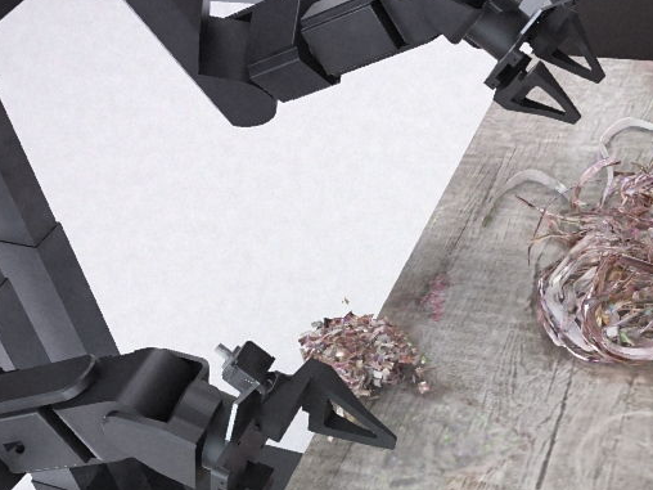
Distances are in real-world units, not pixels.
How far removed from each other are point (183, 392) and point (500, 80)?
0.541 metres

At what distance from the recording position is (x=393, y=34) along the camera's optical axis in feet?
4.365

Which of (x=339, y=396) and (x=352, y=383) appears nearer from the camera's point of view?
(x=339, y=396)

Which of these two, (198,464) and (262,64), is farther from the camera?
(262,64)

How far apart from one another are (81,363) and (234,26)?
0.607 m

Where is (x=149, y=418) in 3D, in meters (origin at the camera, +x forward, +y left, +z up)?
(0.893, 0.128, -0.125)

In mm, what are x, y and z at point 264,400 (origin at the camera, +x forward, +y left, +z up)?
(900, 46, -114)

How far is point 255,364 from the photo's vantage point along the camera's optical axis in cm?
83.8

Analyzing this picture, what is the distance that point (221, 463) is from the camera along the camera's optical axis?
0.862 m

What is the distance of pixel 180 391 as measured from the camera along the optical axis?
3.020 ft

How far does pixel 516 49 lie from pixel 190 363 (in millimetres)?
506

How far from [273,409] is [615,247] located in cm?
43.9

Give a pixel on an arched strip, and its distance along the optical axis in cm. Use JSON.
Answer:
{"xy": [633, 122], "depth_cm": 148.1}

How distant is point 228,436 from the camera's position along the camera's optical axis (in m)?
0.875

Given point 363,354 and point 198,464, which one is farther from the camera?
point 363,354

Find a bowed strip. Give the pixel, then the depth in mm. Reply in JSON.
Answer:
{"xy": [518, 178], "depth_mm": 1445}

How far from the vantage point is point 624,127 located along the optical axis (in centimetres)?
148.3

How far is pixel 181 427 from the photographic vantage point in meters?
0.885

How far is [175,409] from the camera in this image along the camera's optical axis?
0.893 metres
